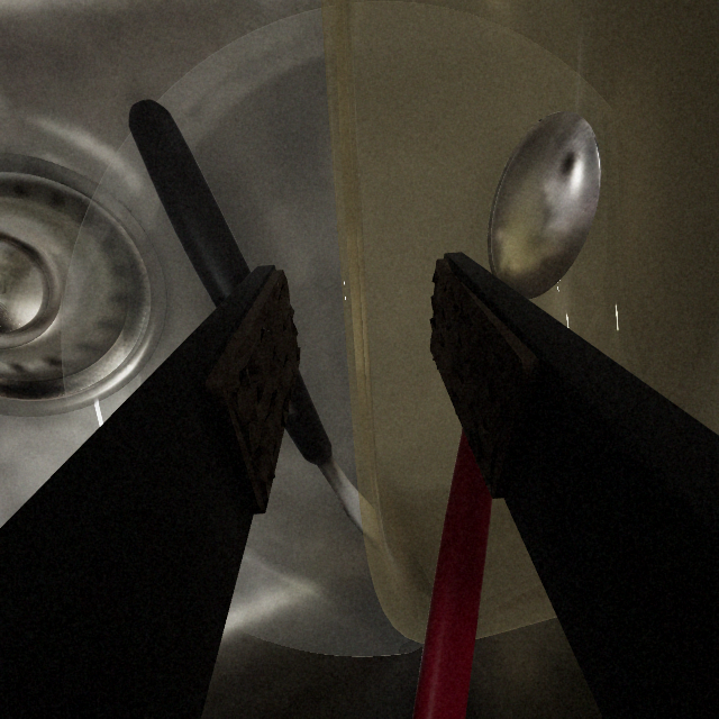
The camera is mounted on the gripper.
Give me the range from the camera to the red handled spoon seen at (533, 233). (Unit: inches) about 4.8 inches
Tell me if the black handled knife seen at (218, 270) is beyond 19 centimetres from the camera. no
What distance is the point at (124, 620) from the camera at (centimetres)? about 2.4 centimetres
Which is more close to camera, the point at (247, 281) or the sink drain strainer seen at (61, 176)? the point at (247, 281)
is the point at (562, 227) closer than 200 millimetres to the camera yes
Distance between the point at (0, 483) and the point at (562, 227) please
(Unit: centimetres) about 21.7 centimetres
